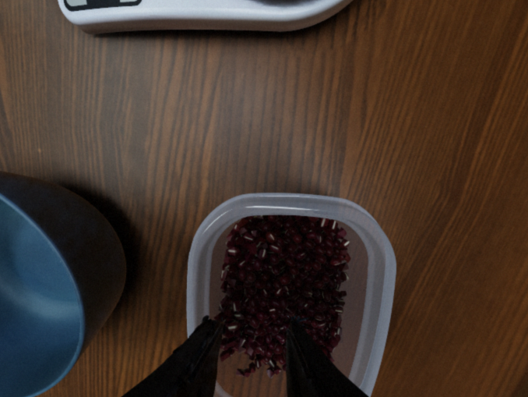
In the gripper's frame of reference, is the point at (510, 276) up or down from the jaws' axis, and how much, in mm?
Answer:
Move the gripper 29 mm down.
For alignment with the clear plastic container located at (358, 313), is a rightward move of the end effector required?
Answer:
Yes
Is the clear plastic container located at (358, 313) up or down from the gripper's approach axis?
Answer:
You'd move down.
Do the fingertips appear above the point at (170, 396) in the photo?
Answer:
Yes.
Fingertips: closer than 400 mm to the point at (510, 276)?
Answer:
Yes
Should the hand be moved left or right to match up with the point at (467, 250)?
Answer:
Right, as far as I can tell.
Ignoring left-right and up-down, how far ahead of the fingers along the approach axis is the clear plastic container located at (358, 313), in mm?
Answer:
Roughly 35 mm ahead of the tips.
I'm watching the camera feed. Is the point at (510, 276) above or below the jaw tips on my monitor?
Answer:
The point at (510, 276) appears above the jaw tips in the 2D image.
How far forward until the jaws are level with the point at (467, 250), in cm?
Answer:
9.1 cm ahead.
